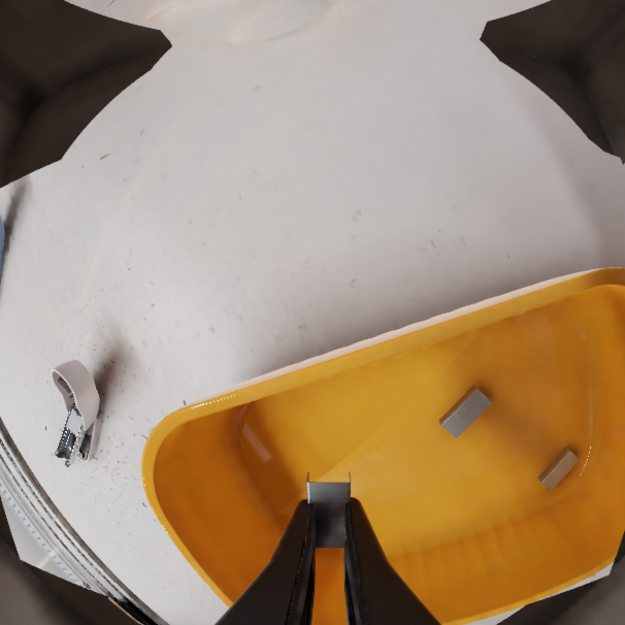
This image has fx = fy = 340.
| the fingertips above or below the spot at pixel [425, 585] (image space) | Above |
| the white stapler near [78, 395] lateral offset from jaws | Left by 5.7 inches |
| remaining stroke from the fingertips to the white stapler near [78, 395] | 2.5 inches |
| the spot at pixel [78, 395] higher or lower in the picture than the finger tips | Higher |
